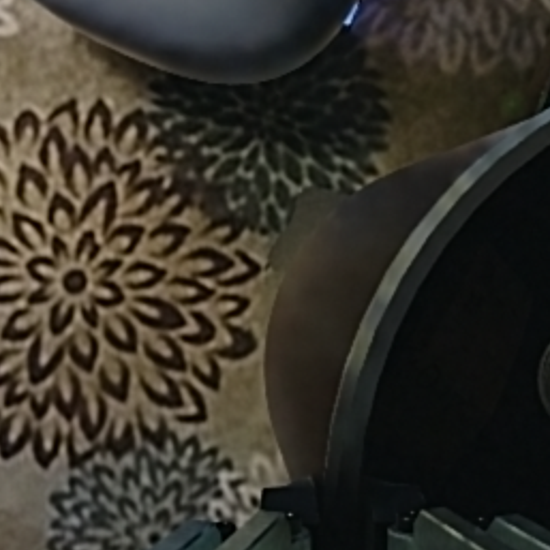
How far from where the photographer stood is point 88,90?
49.11 inches

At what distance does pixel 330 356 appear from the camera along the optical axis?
0.732 ft

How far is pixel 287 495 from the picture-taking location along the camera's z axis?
18.9cm

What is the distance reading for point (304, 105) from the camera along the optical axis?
1.24m

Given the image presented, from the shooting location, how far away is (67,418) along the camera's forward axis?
4.194 feet

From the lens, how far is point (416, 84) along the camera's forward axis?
123.7 cm

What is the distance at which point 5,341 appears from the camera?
4.177 ft

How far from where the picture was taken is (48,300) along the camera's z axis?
4.160ft
